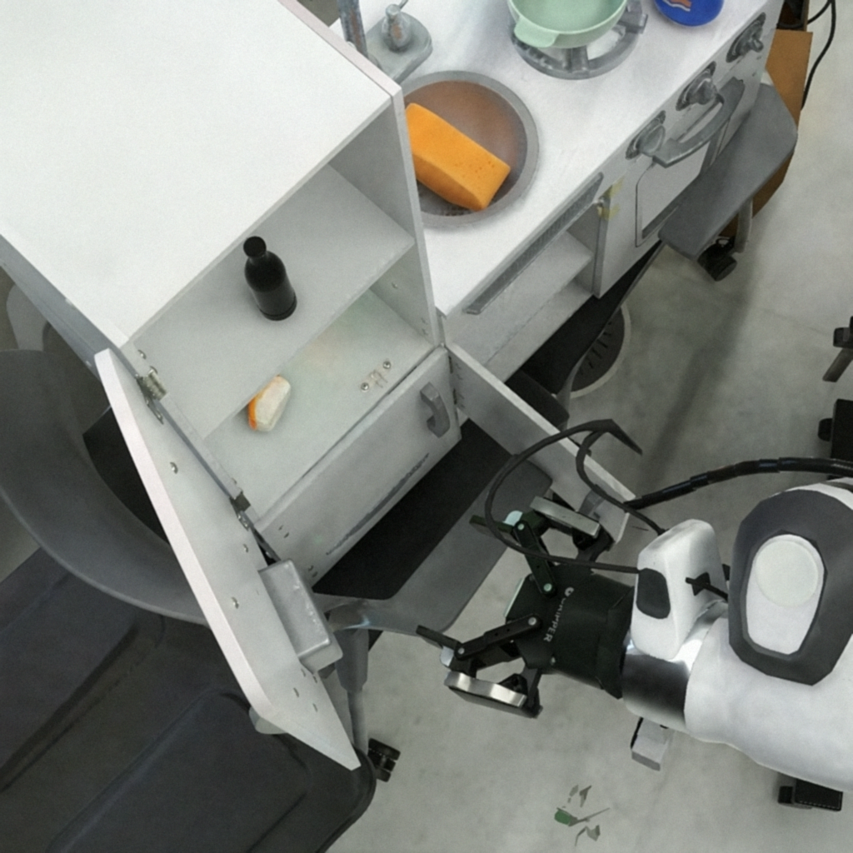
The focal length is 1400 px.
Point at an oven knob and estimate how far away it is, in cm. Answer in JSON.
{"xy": [654, 134], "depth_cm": 137.9}
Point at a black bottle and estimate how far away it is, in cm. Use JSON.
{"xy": [280, 301], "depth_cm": 109.5}
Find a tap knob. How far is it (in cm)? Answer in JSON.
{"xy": [396, 23], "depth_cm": 132.9}
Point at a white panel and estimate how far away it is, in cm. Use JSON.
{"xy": [277, 605], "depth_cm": 117.0}
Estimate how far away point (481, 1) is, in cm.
139.1
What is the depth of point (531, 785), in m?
1.999
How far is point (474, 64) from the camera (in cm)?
137.0
